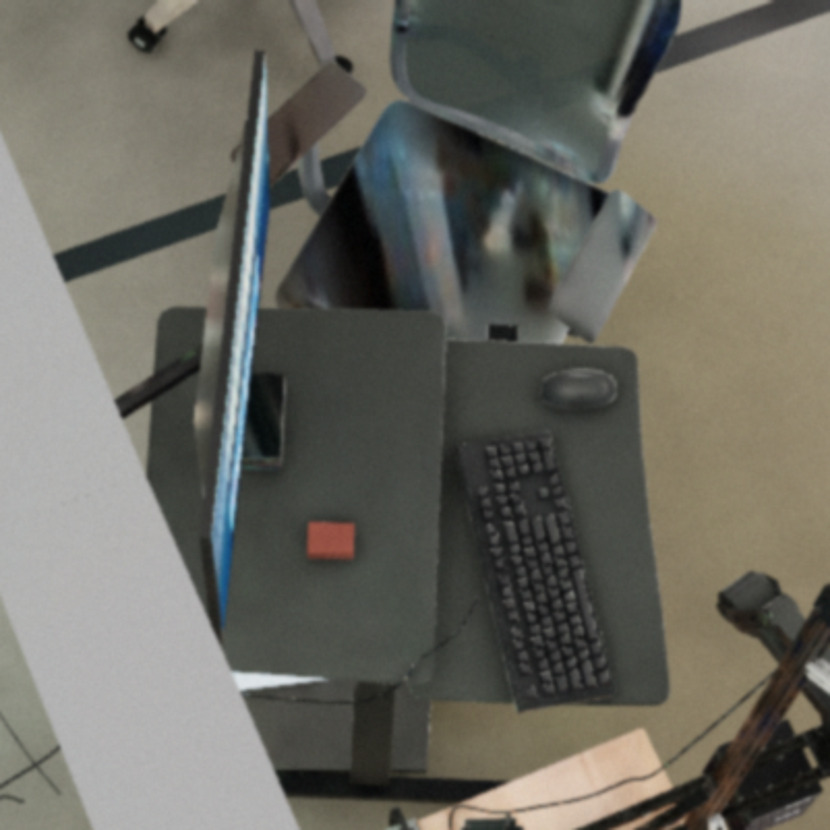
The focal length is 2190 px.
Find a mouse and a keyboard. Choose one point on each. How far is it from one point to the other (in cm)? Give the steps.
Mouse: at (574, 396), depth ≈ 346.7 cm
Keyboard: at (518, 479), depth ≈ 343.3 cm
Difference across the image ≈ 16.1 cm
Depth difference = 346.7 - 343.3 = 3.4 cm
Total distance = √(difference across the image² + depth difference²) = √(16.1² + 3.4²) = 16.5 cm
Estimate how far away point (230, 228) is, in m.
2.967
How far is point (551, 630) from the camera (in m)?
3.351
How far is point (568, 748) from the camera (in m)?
4.230
